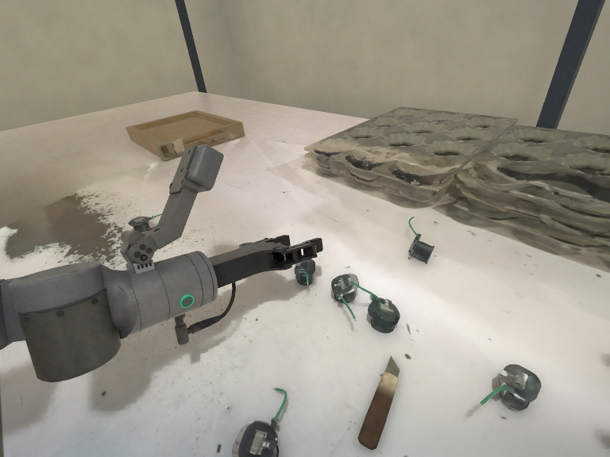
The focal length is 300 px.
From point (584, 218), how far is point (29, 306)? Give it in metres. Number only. 0.683
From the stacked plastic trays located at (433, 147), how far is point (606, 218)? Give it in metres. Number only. 0.366
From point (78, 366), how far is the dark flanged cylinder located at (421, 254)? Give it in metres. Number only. 0.430
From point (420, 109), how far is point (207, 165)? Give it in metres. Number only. 0.911
